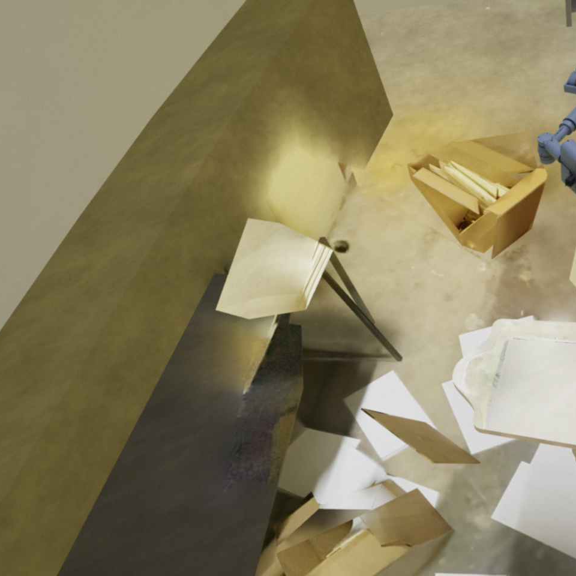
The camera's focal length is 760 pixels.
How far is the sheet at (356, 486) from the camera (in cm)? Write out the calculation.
Physical size ≈ 21.8 cm
Edge pixels: (342, 509), (372, 462)
Apparent size = √((372 − 342)² + (509 − 462)²) = 56 px
Distance from the camera = focal length × physical size ÷ apparent size = 760 × 21.8 ÷ 56 = 295.9 cm
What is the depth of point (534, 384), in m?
1.974
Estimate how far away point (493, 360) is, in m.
2.058
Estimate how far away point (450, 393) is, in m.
3.127
